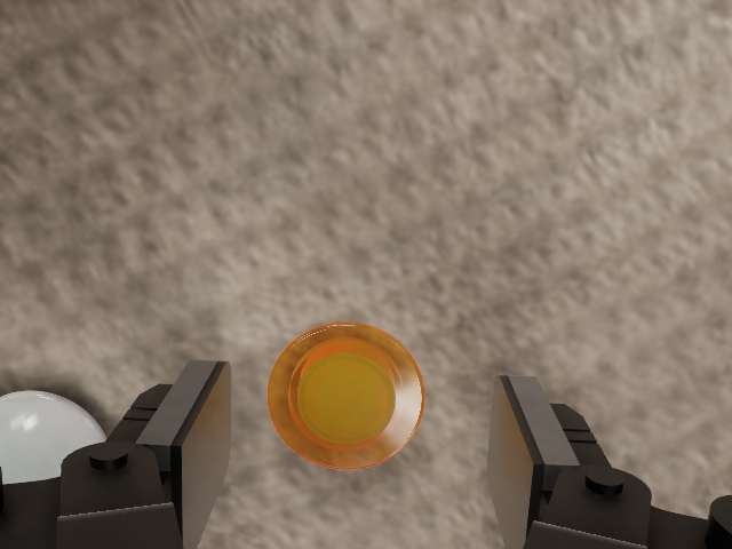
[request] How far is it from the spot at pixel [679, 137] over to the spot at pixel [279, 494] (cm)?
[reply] around 10.5 cm
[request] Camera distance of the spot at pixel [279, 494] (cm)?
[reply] around 17.7 cm
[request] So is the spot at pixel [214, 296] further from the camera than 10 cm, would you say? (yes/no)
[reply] yes
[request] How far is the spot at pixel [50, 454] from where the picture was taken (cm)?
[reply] around 16.3 cm
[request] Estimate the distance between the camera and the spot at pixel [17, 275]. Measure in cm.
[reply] around 16.5 cm
